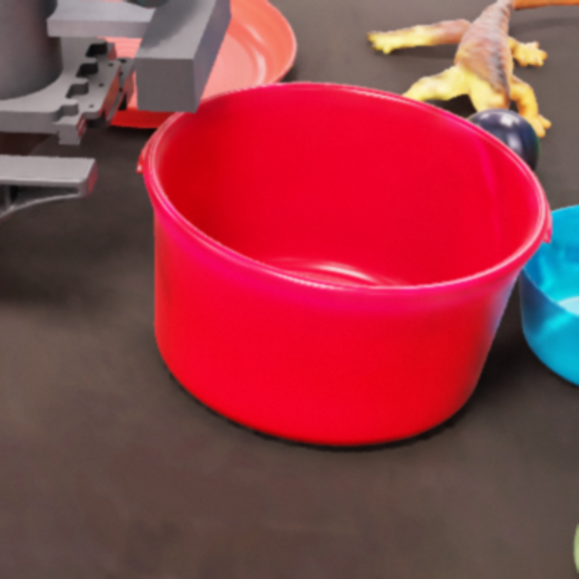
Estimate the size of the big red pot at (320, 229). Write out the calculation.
Actual size ≈ 15.9 cm
Edge pixels: (154, 264), (525, 264)
Apparent size = 525 − 154 = 371 px
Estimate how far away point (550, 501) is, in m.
0.950
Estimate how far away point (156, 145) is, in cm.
98.5
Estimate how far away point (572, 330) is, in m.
0.994
